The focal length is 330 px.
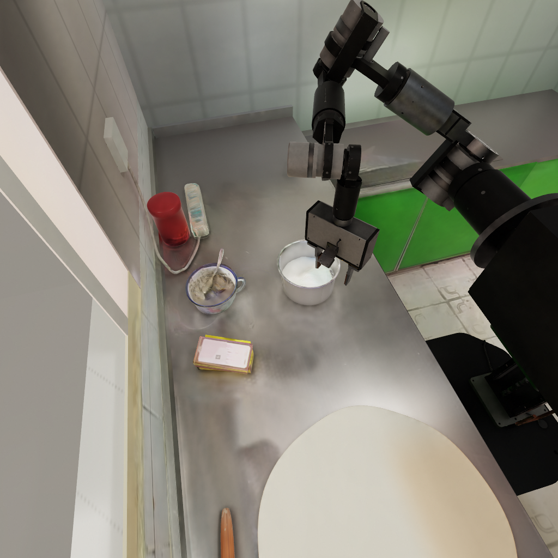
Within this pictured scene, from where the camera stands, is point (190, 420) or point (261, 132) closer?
point (190, 420)

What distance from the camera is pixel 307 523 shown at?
1.907 feet

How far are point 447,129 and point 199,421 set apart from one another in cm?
85.3

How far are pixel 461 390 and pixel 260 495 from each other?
87.7cm

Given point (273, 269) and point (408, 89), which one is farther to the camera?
point (273, 269)

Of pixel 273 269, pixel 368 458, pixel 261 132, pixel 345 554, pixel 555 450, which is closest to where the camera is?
pixel 345 554

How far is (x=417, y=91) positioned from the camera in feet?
2.307

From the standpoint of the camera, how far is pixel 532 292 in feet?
1.990

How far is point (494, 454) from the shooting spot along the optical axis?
40.93 inches

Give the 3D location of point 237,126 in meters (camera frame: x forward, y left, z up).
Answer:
(1.392, 0.177, 0.646)

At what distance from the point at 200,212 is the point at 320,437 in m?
0.717

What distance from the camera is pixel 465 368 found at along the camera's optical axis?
3.967 ft

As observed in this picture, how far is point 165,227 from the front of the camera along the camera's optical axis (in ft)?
3.016

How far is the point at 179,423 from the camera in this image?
68.9cm

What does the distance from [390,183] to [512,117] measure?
2.674ft

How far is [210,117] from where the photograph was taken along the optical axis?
1.359 meters

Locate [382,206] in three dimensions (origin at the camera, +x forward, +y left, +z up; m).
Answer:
(1.327, -0.420, 0.292)

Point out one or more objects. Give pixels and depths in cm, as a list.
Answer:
- long brown wooden rolling pin (226, 526): 56.5 cm
- small box (234, 350): 70.5 cm
- power strip (193, 207): 103.7 cm
- red plastic jar (174, 227): 92.8 cm
- enamel mug (227, 284): 86.5 cm
